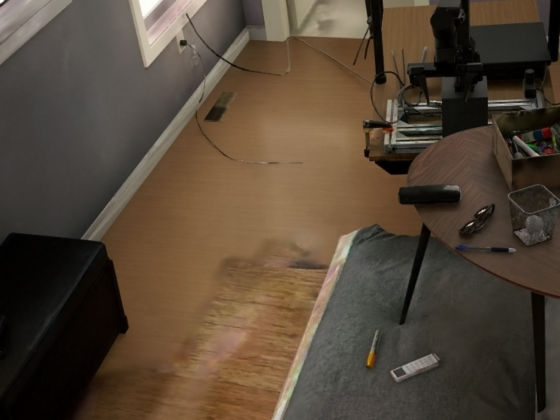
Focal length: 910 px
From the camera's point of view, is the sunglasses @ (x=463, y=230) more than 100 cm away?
yes
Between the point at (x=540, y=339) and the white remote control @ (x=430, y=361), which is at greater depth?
That would be the white remote control @ (x=430, y=361).
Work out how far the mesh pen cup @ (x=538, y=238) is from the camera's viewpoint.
Its depth is about 216 cm.
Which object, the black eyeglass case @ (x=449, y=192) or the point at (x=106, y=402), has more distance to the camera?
Probably the point at (x=106, y=402).
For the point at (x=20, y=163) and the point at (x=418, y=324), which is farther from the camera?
The point at (x=20, y=163) is further away.
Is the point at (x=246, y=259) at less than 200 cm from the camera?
no
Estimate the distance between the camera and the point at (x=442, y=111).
Close to 283 cm.
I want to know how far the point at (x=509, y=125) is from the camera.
Close to 250 cm.
